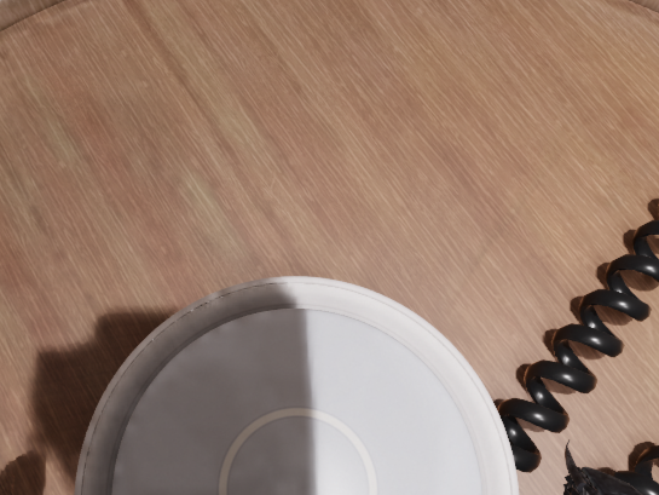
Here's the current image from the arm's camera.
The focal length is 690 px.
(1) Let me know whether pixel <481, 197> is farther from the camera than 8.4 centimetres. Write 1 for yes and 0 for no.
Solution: 1
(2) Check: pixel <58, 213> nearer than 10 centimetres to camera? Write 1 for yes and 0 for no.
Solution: 0
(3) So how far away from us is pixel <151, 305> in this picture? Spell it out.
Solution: Eighteen centimetres
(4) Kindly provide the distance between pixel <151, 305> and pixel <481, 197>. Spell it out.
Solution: Ten centimetres
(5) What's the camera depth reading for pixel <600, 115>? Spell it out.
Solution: Twenty-one centimetres
